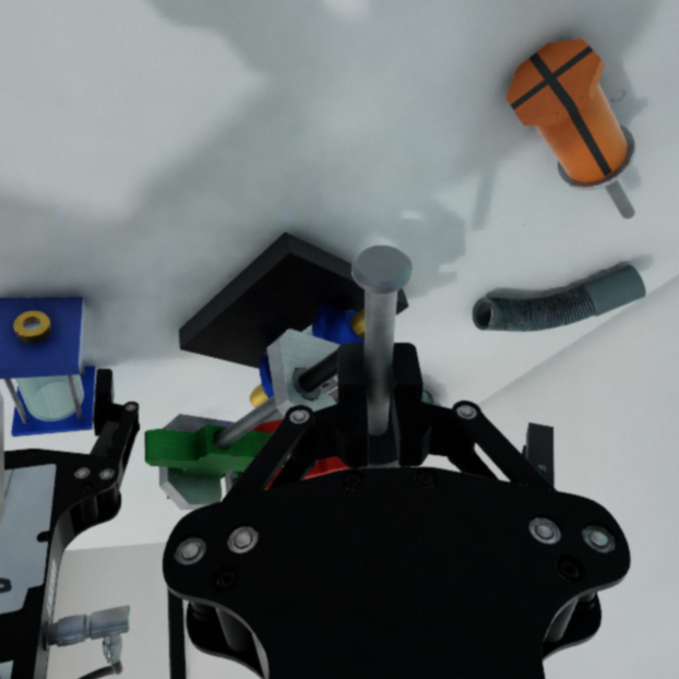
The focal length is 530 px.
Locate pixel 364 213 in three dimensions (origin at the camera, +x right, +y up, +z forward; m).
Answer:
(0.015, 0.074, 0.306)

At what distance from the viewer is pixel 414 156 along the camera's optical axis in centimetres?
27.6

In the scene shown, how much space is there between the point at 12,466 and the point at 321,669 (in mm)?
204

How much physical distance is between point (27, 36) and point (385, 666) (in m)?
0.227

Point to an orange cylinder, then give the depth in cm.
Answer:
(573, 124), 23.2 cm

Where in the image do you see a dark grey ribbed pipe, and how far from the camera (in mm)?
(585,299), 414 mm

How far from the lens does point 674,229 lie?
1.279 feet

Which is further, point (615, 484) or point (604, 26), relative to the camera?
point (615, 484)

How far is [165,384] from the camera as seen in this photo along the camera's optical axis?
1.397ft

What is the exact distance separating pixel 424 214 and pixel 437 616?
0.840 feet

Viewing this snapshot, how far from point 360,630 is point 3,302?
0.290m

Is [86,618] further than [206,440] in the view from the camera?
No

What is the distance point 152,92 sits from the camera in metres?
0.217

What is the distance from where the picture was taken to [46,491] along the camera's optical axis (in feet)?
0.769

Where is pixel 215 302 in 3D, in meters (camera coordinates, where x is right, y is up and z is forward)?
(-0.077, 0.024, 0.336)

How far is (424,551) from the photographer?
4.16 inches

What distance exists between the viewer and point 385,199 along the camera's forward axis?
0.299 m

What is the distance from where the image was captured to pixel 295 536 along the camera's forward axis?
10.9 cm
